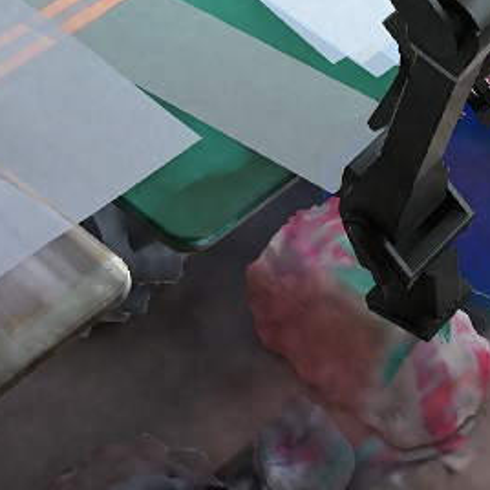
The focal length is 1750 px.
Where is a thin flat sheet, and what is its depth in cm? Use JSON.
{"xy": [271, 110], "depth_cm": 161.8}
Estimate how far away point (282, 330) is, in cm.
235.3
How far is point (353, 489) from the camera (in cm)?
226.3
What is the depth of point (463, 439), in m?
2.288
